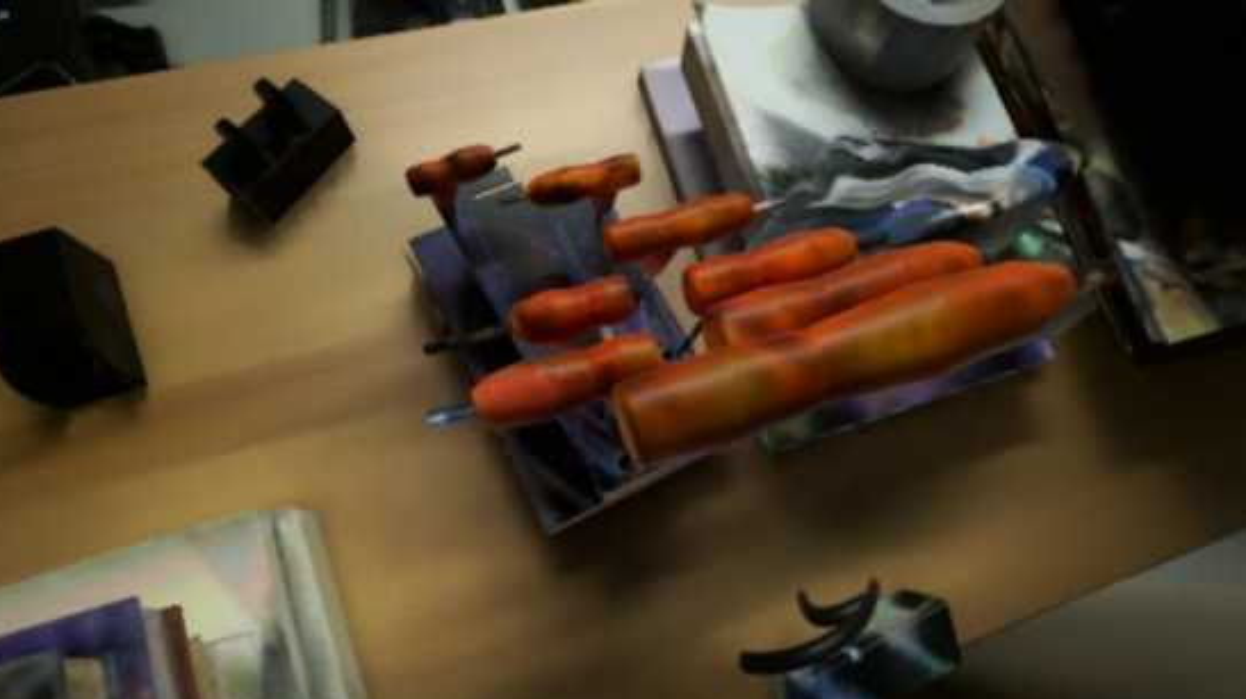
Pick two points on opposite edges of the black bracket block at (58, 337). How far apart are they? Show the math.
Actual size ≈ 9.4 cm
Endpoints: (29, 234), (79, 407)
Size in pixels = √((79 - 29)² + (407 - 234)²) = 180 px
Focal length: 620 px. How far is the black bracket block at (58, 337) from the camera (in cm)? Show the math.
Depth = focal length × actual size / size in pixels = 620 × 9.4 / 180 = 32.4 cm
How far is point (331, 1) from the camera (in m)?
0.59
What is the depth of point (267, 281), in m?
0.38
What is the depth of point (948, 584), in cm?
39.5
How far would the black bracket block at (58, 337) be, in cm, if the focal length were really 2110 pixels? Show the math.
Depth = focal length × actual size / size in pixels = 2110 × 9.4 / 180 = 110.2 cm
